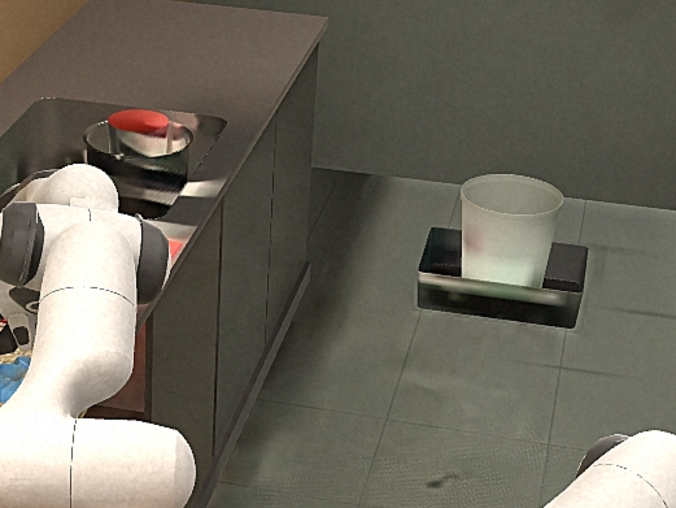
**Quick one: the spot at pixel (109, 296) nearer the lens than the spot at pixel (5, 296)? Answer yes or no.**
Yes.

**Which is nearest the camera out of the spot at pixel (87, 130) and the spot at pixel (3, 433)? Answer in a sentence.**
That would be the spot at pixel (3, 433).

**Tell me how far into the scene the spot at pixel (122, 369) sits, measured from the camera. In m, please. Answer in a sentence.**
Its depth is about 1.86 metres.

**I want to know how far the spot at pixel (51, 228) is from the camera. In m, please. Tell me briefly.**
1.98 metres.

**Tell me the distance from the viewpoint to the spot at pixel (104, 313). In m, please. Tell me briefly.**
1.86 metres, roughly.

**Please compute the straight-line distance between the spot at pixel (104, 313) and the spot at pixel (87, 130). In m, please. Tell me briefly.**
About 1.70 metres, straight-line.

